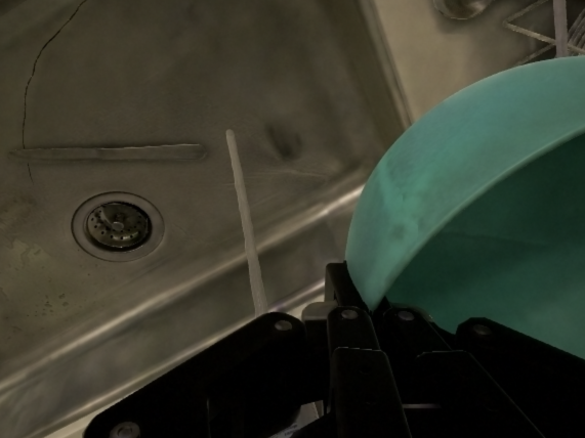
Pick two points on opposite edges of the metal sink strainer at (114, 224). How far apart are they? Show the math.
Actual size ≈ 7.9 cm
Opposite edges: (87, 224), (148, 224)
Size in pixels = 148 - 87 = 61 px
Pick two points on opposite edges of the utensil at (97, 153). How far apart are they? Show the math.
Actual size ≈ 22.0 cm
Opposite edges: (7, 156), (206, 151)
Size in pixels = √((206 - 7)² + (156 - 151)²) = 199 px
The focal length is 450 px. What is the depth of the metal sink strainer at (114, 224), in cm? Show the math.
Depth = focal length × actual size / size in pixels = 450 × 7.9 / 61 = 58.3 cm
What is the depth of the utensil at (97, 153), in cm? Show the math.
Depth = focal length × actual size / size in pixels = 450 × 22.0 / 199 = 49.7 cm
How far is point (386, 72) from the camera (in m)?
0.404
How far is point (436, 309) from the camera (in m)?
0.232
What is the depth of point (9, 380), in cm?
66.4
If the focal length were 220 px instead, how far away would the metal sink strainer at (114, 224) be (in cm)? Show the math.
Depth = focal length × actual size / size in pixels = 220 × 7.9 / 61 = 28.5 cm
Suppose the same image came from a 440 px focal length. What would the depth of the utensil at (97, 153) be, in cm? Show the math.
Depth = focal length × actual size / size in pixels = 440 × 22.0 / 199 = 48.6 cm
